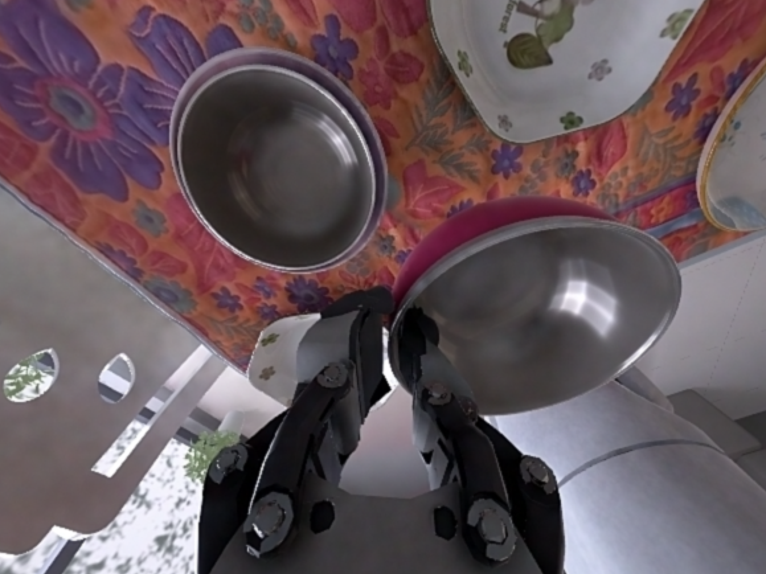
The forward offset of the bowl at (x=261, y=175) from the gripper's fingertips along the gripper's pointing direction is one hundred twenty-five millimetres.
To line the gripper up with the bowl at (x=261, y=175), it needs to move one hundred fourteen millimetres left.
